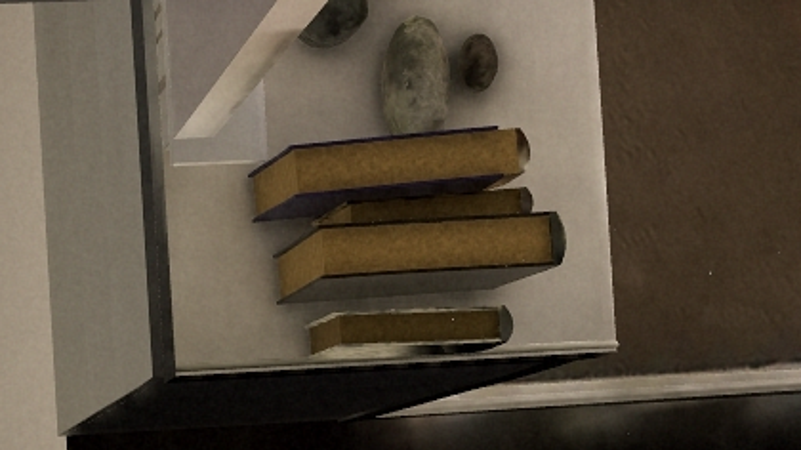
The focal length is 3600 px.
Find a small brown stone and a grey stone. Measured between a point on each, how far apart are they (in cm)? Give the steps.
Small brown stone: pixel (470, 69), depth: about 239.4 cm
Grey stone: pixel (420, 71), depth: about 236.3 cm
Offset in the image plane: about 3.2 cm
Depth offset = 239.4 - 236.3 = 3.1 cm
Straight-line distance = sqrt(offset in the image plane^2 + depth offset^2) = sqrt(3.2^2 + 3.1^2) = 4.5 cm
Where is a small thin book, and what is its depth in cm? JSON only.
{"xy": [412, 323], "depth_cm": 225.7}
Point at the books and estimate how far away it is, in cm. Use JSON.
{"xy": [454, 265], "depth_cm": 219.6}
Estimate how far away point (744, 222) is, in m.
3.697
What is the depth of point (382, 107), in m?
2.404
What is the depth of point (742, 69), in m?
3.706
